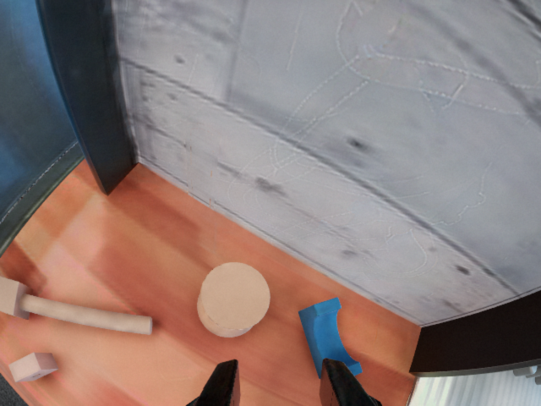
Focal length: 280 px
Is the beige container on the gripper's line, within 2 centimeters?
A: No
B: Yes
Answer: A
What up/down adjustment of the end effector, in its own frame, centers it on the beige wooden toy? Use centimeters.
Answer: up 0.8 centimeters
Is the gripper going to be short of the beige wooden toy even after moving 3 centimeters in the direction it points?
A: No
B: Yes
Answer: A
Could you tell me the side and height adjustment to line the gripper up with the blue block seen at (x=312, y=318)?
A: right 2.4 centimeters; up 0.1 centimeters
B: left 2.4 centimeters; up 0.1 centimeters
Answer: A
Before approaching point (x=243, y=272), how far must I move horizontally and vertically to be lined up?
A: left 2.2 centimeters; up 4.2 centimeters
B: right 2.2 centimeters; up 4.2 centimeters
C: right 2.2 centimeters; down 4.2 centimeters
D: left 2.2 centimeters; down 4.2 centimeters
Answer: A
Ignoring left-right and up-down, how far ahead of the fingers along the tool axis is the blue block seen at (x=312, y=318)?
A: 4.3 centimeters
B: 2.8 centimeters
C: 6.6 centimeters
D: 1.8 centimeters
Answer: C
